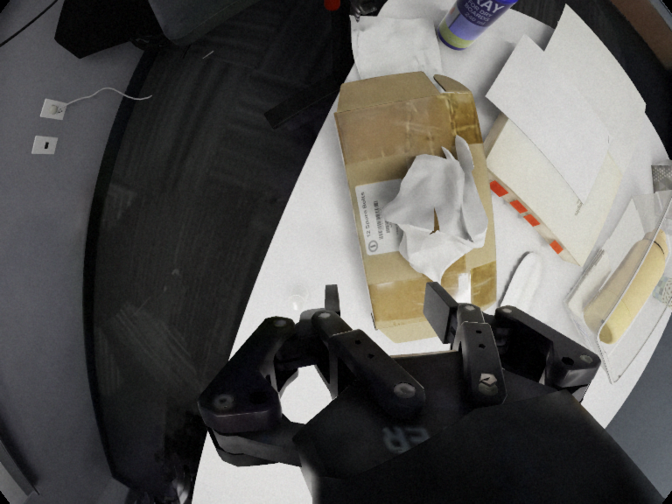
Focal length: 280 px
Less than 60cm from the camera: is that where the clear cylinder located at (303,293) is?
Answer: yep
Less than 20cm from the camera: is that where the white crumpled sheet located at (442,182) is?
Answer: nope
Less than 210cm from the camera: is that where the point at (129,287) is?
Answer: yep
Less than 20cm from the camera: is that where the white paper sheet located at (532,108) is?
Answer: nope
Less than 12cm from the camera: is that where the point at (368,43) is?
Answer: nope
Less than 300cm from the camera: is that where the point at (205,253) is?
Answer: yep
